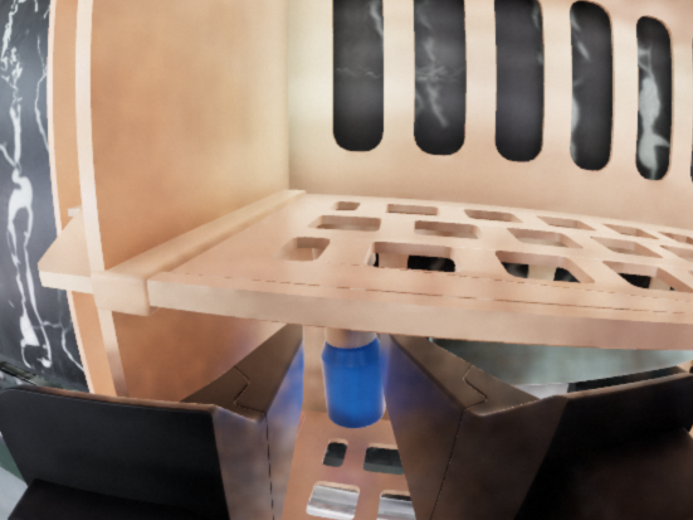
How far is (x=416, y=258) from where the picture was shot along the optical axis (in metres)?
0.132

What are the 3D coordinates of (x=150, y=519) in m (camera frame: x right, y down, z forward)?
(-0.021, 0.029, 0.036)

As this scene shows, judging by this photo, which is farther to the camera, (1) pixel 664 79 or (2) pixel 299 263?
(1) pixel 664 79

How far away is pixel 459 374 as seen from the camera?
73mm

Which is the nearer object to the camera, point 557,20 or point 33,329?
point 557,20

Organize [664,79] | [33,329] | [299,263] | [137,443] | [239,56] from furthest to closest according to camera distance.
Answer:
[33,329] > [664,79] > [239,56] > [299,263] > [137,443]

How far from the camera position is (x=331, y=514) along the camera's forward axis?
180 mm

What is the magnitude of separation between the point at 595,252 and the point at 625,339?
36 mm

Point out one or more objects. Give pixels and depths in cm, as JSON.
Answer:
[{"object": "small blue bottle", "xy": [354, 408], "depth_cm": 12.3}]

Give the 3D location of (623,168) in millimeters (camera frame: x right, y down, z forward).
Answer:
(87, -29, 109)

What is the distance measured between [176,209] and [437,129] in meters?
0.085

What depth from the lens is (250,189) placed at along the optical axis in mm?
96

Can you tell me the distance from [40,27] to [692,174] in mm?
263

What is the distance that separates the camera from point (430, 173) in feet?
0.392

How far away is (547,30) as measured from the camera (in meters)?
0.101

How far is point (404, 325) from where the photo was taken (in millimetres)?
43

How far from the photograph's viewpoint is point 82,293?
11.3 centimetres

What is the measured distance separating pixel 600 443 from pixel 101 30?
0.079 meters
